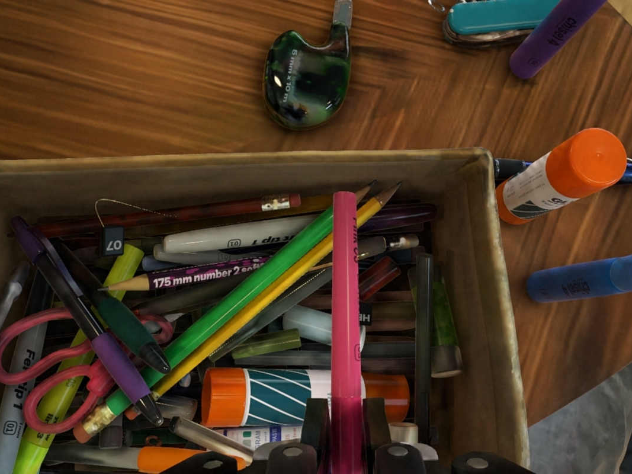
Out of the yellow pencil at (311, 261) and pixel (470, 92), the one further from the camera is pixel (470, 92).
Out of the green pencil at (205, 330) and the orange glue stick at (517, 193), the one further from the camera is the orange glue stick.
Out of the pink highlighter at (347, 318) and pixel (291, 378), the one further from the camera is pixel (291, 378).
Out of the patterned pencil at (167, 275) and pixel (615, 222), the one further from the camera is pixel (615, 222).
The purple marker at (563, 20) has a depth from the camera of 32.2 centimeters.
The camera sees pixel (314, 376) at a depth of 31.6 centimeters.
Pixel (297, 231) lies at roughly 31.0 centimeters from the camera.
